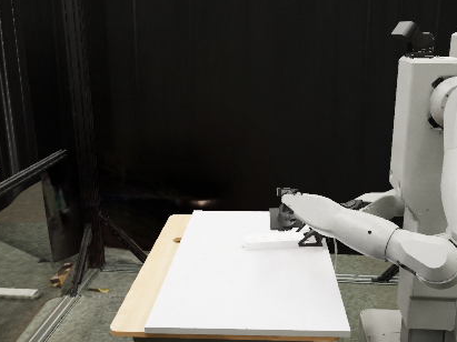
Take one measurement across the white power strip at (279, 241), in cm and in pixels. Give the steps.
True size ≈ 18.9 cm
Edges: (243, 243), (300, 240)
Size in pixels = sqrt((300 - 243)^2 + (243 - 240)^2) = 57 px
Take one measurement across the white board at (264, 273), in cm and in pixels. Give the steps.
True size ≈ 50.2 cm
Edges: (168, 271), (334, 275)
Size in pixels = sqrt((334 - 168)^2 + (275 - 271)^2) = 166 px
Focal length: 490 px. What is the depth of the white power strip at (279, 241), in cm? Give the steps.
Depth = focal length * true size / size in pixels = 490 * 18.9 / 57 = 162.5 cm
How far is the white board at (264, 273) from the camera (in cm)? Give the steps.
Depth = focal length * true size / size in pixels = 490 * 50.2 / 166 = 148.2 cm
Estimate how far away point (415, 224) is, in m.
1.556
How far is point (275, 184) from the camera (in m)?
3.029
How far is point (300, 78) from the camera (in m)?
2.863
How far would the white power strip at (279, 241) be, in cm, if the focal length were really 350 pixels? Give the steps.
Depth = focal length * true size / size in pixels = 350 * 18.9 / 57 = 116.1 cm
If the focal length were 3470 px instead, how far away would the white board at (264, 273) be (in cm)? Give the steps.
Depth = focal length * true size / size in pixels = 3470 * 50.2 / 166 = 1049.4 cm
